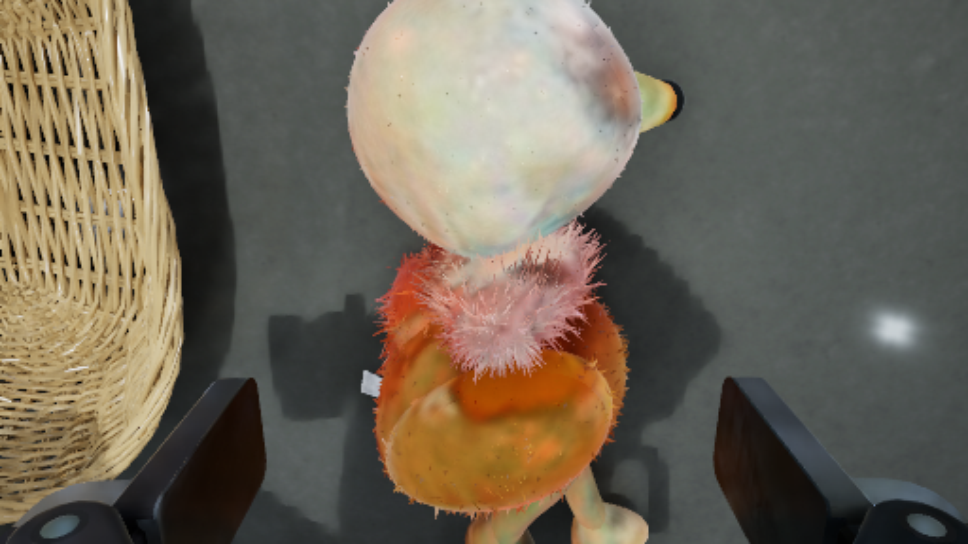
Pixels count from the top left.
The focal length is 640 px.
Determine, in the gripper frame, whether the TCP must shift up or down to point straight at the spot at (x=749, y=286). Down
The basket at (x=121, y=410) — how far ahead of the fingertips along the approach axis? 8.3 centimetres
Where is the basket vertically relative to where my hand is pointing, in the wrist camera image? Down 5.5 centimetres
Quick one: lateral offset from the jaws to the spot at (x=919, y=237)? Right 16.7 centimetres
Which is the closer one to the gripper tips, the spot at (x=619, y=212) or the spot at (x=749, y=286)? The spot at (x=619, y=212)
